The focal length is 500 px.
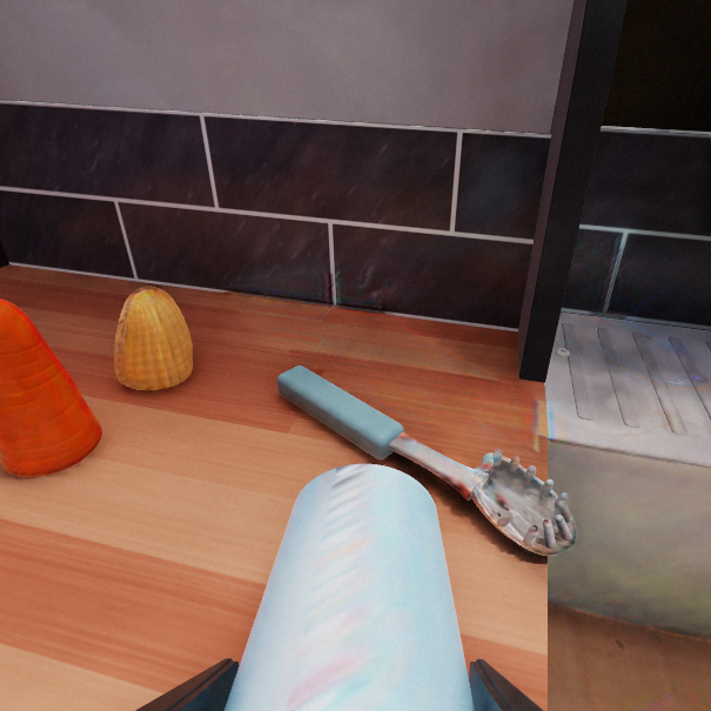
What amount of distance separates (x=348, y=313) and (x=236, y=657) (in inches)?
7.16

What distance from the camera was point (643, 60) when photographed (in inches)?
10.24

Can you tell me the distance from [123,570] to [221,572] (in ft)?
0.089

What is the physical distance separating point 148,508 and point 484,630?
10.8 cm

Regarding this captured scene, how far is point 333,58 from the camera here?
0.714 ft

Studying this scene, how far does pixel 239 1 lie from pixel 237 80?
0.100 ft

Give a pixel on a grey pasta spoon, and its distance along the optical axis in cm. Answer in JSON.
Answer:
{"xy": [540, 528], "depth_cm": 15.0}

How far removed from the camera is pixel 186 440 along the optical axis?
0.625 feet

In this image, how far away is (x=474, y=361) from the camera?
0.233 metres

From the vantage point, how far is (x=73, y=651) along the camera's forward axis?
12.7 centimetres

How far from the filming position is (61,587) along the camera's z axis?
5.57 inches

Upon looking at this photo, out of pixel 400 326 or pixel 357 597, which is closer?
pixel 357 597

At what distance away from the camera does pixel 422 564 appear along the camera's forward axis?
10.1 centimetres

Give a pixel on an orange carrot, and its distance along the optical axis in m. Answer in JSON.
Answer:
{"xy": [34, 391], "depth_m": 0.164}

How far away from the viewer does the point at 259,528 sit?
6.13 inches

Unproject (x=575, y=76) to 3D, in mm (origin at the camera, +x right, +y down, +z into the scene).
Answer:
(72, -90, 156)

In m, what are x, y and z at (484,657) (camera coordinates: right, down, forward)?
(0.032, 0.074, 0.121)

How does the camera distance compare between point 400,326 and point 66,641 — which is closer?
point 66,641

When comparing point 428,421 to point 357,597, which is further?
point 428,421
